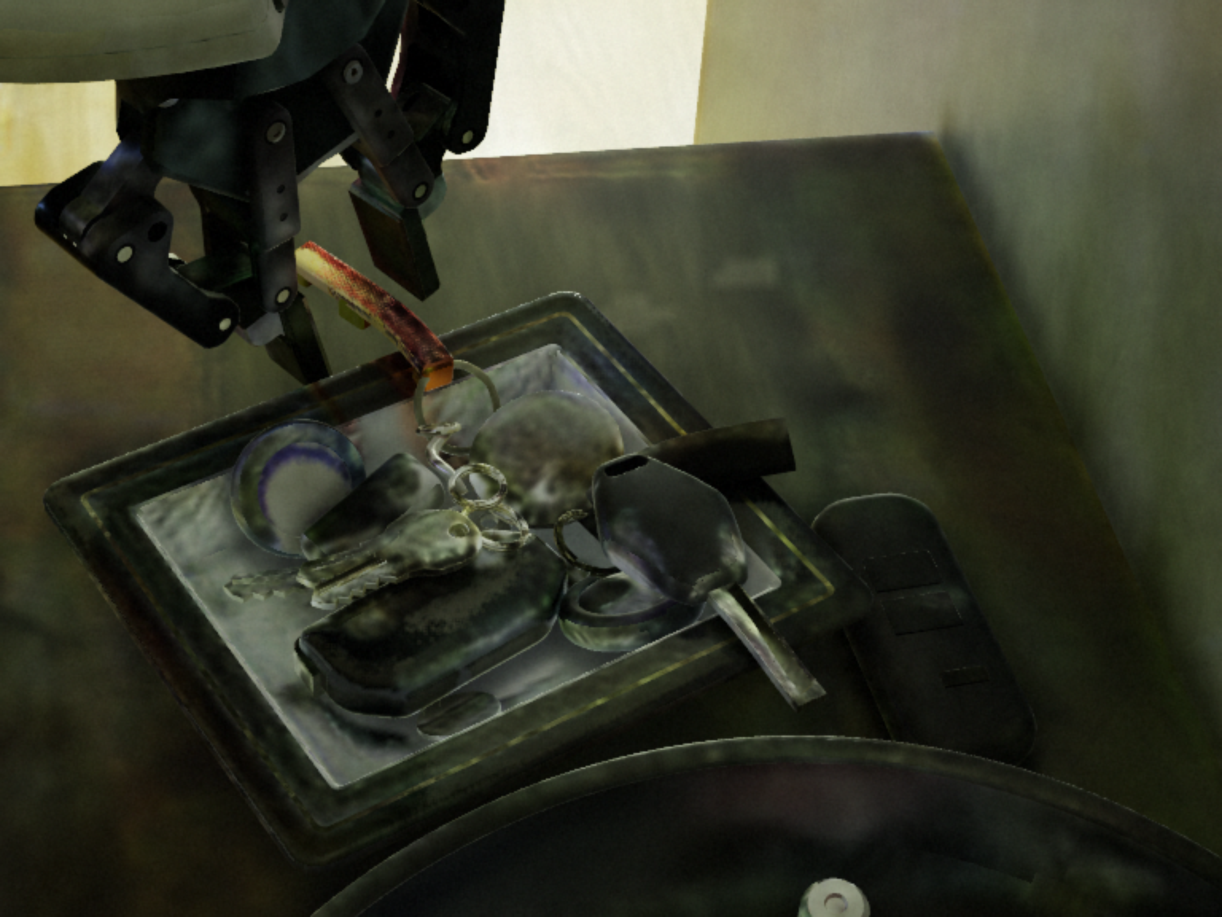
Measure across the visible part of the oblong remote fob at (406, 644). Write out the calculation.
True span: about 7.2 cm
Edges: (313, 697), (561, 558)
Span in the image = sqrt((561 - 313)^2 + (697 - 558)^2) = 284 px
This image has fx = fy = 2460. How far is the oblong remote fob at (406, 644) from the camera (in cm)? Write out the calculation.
Distance from the camera = focal length * true span / span in the image = 2460 * 7.2 / 284 = 62.4 cm
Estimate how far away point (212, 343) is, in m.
0.632
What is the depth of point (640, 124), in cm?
209.0
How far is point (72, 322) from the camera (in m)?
0.713
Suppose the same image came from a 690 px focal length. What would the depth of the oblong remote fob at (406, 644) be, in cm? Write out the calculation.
Distance from the camera = focal length * true span / span in the image = 690 * 7.2 / 284 = 17.5 cm
